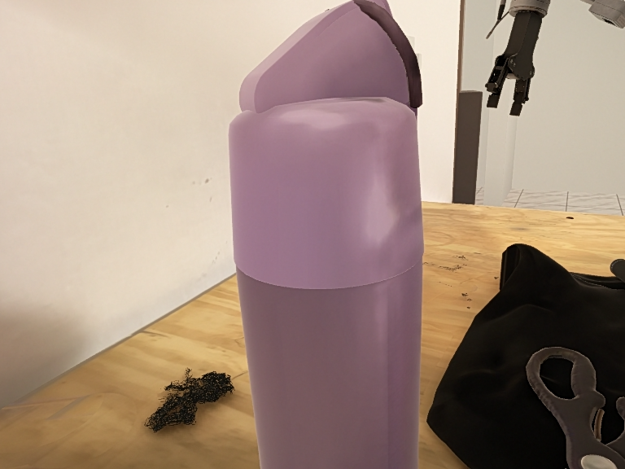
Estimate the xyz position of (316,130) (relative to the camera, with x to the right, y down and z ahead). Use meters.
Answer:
(0.001, -0.029, 0.127)

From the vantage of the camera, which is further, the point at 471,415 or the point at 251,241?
the point at 471,415

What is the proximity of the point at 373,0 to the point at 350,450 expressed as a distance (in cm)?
14.8

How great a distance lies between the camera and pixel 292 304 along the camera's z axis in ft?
0.470

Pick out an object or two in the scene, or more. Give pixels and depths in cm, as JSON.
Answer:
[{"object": "black handled scissors", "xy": [579, 432], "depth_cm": 26.4}, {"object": "purple water bottle", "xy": [337, 343], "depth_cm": 14.5}]

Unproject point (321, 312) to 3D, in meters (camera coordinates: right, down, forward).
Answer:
(0.003, 0.024, 0.142)

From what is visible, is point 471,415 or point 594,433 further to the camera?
point 471,415

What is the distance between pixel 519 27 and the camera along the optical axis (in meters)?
0.714

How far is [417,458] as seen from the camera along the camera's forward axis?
18.7 cm

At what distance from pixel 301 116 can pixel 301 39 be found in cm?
2.6

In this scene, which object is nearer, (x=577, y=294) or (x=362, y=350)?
(x=362, y=350)

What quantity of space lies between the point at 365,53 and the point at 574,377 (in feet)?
0.922

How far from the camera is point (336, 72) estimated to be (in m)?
0.143

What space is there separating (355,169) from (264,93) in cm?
3.6

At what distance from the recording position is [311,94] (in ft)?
0.465

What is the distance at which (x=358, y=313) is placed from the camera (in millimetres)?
143

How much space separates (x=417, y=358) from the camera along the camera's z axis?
0.168 meters

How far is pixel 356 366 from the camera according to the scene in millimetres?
149
